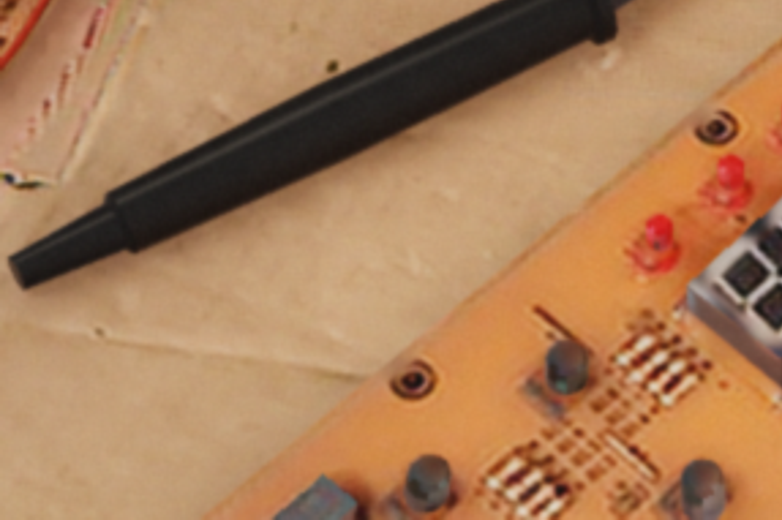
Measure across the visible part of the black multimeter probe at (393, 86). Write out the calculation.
True size ~ 1.1 cm
Edges: (379, 54), (412, 127)
Size in the image = sqrt((412 - 379)**2 + (127 - 54)**2) = 80 px
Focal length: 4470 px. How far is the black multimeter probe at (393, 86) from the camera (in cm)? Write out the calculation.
Depth = focal length * true size / size in the image = 4470 * 1.1 / 80 = 61.5 cm
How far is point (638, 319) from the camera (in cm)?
61.7
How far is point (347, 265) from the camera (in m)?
0.624
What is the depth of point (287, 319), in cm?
61.8
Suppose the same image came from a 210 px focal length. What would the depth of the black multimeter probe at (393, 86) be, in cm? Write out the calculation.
Depth = focal length * true size / size in the image = 210 * 1.1 / 80 = 2.9 cm
